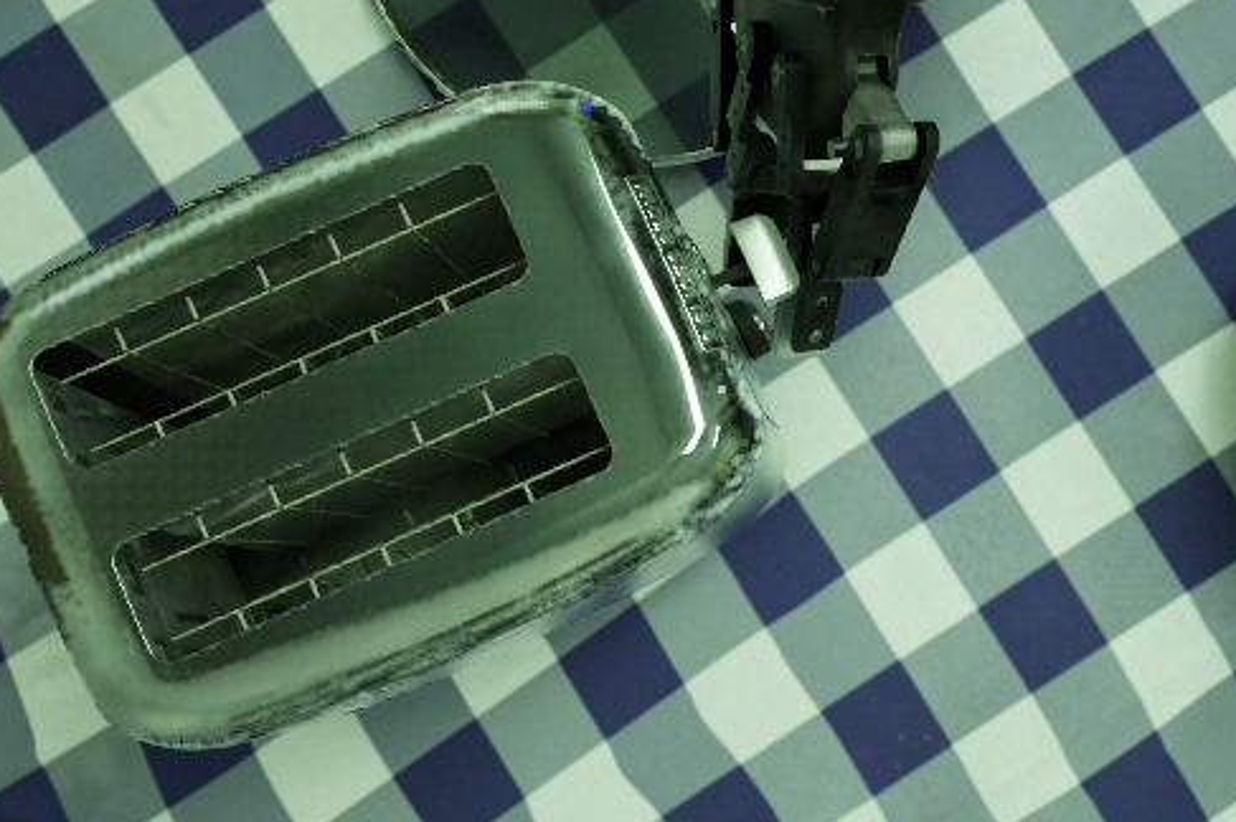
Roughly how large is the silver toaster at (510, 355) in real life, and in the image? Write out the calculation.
Real size ≈ 23.6 cm
Edge pixels: (27, 563), (781, 240)
Size in the image = √((781 - 27)² + (563 - 240)²) = 820 px
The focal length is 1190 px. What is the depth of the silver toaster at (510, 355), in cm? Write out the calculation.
Depth = focal length · real size / size in the image = 1190 · 23.6 / 820 = 34.2 cm
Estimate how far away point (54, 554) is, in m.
0.326
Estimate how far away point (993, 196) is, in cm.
51.9
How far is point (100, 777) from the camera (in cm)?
50.5
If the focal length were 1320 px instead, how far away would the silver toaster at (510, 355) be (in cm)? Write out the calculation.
Depth = focal length · real size / size in the image = 1320 · 23.6 / 820 = 38.0 cm
